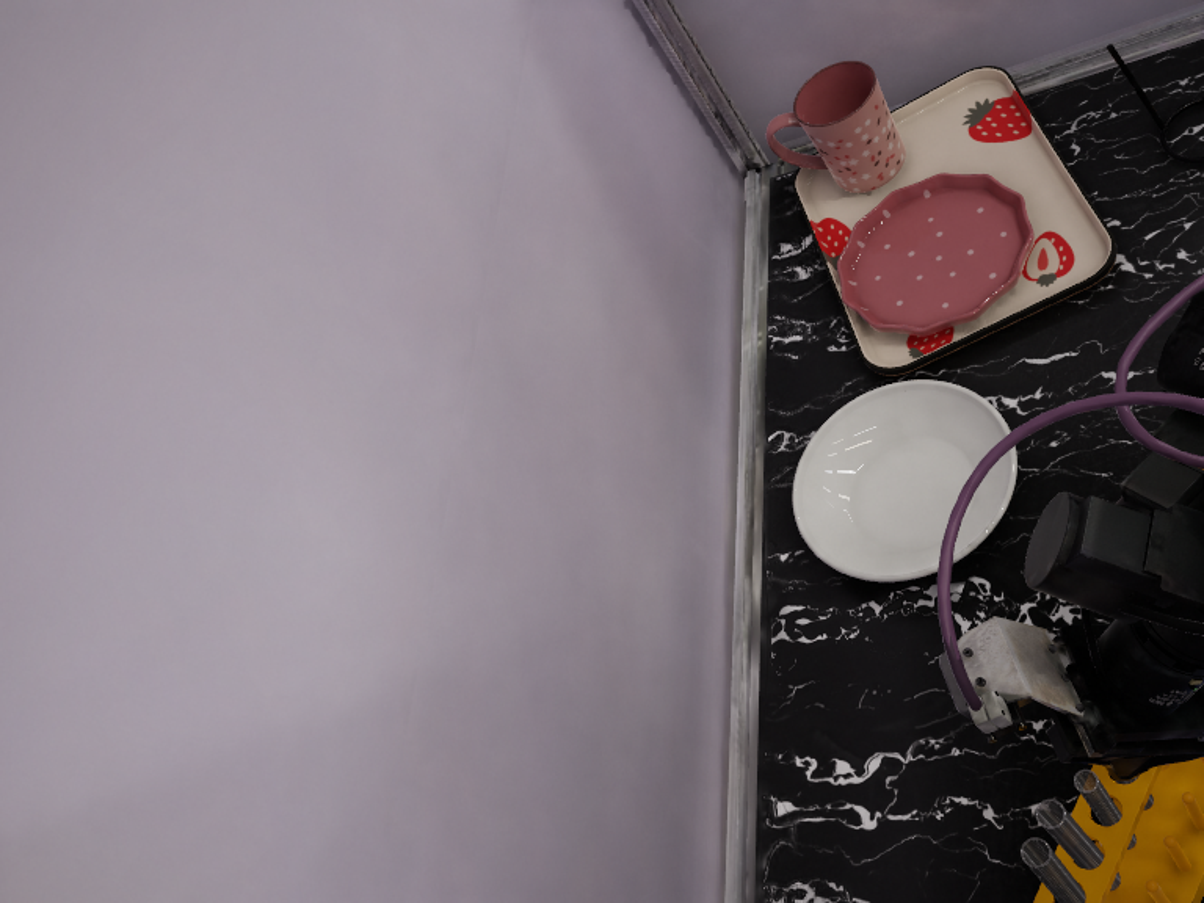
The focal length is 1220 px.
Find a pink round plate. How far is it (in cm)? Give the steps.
Pixel: (911, 239)
Edge pixels: (840, 285), (1029, 222)
Size in the image = sqrt((1029 - 840)^2 + (285 - 222)^2) = 199 px
True size ≈ 19.6 cm
Distance = focal length * true size / size in the image = 1220 * 19.6 / 199 = 120.2 cm
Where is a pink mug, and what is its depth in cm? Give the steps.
Pixel: (828, 115)
Edge pixels: (800, 87), (891, 179)
Size in the image = sqrt((891 - 800)^2 + (179 - 87)^2) = 129 px
True size ≈ 14.2 cm
Distance = focal length * true size / size in the image = 1220 * 14.2 / 129 = 134.3 cm
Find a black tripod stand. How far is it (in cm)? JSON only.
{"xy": [1129, 77], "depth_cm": 115.3}
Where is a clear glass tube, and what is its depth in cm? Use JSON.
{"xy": [1071, 836], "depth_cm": 77.5}
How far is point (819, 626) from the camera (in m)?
1.123
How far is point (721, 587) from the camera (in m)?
1.235
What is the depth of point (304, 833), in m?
0.657
